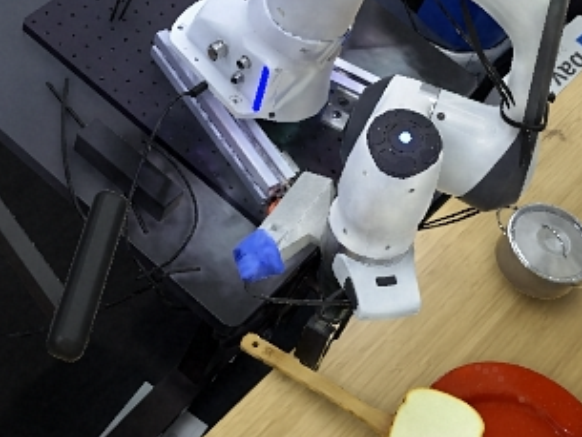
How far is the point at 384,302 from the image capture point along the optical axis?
3.946 feet

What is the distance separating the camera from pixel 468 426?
4.764ft

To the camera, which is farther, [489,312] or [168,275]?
[489,312]

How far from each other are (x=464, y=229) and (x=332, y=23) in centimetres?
37.9

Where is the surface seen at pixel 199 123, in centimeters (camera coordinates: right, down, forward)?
(-12.0, -12.6, 162.1)

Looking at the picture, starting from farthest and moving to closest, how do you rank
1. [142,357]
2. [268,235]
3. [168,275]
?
[142,357] > [168,275] > [268,235]

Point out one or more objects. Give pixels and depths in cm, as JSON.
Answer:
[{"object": "wooden spatula", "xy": [382, 428], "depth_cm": 145.1}]

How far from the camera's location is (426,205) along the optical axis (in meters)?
1.164

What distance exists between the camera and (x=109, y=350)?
222.2cm

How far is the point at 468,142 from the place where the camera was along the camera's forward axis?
119.3 centimetres

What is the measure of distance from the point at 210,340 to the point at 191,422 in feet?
0.784

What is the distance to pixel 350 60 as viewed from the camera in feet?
5.854

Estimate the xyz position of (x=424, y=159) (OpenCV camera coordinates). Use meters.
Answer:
(0.119, -0.053, 1.122)

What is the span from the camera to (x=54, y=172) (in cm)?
152.7

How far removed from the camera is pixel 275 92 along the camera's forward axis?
1543 mm

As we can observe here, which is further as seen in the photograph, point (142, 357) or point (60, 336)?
point (142, 357)

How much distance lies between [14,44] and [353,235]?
25.73 inches

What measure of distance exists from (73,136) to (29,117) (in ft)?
0.204
